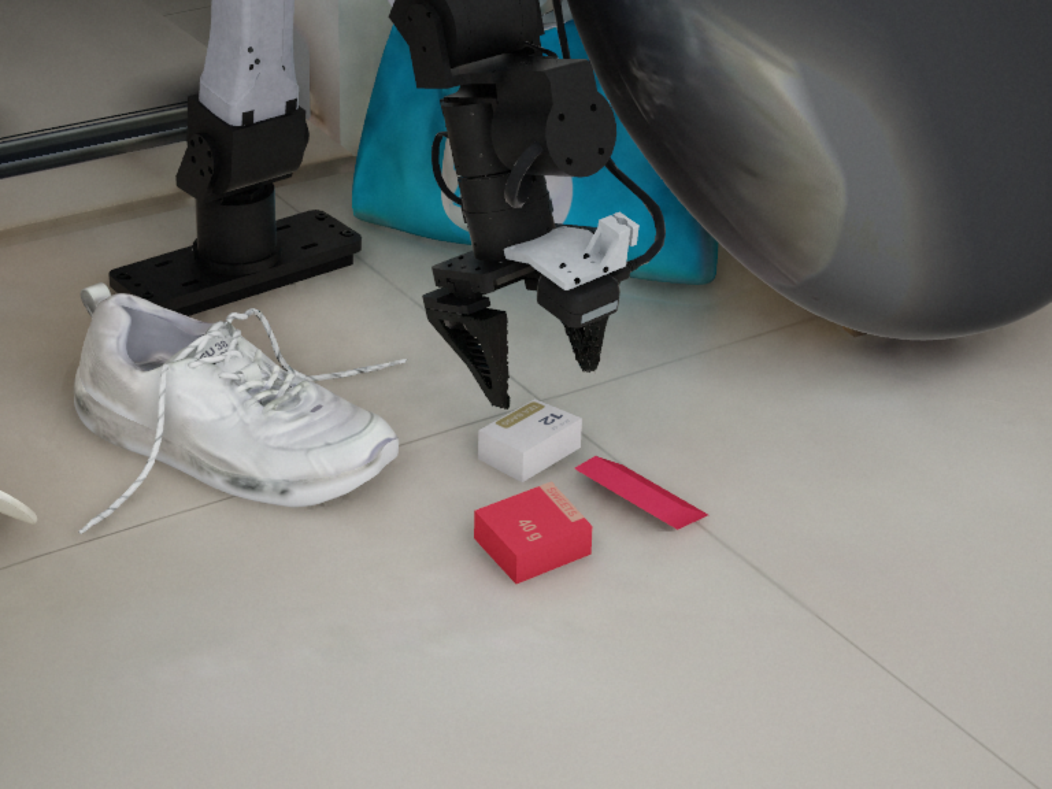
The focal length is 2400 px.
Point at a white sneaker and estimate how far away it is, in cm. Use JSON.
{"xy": [225, 440], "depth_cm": 163.3}
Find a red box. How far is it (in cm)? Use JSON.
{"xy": [532, 530], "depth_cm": 156.3}
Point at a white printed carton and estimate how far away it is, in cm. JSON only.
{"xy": [506, 444], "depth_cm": 165.8}
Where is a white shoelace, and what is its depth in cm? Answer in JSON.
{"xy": [104, 514], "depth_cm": 160.4}
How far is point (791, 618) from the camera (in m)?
1.529
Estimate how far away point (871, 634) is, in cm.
151.6
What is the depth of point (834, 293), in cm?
169.1
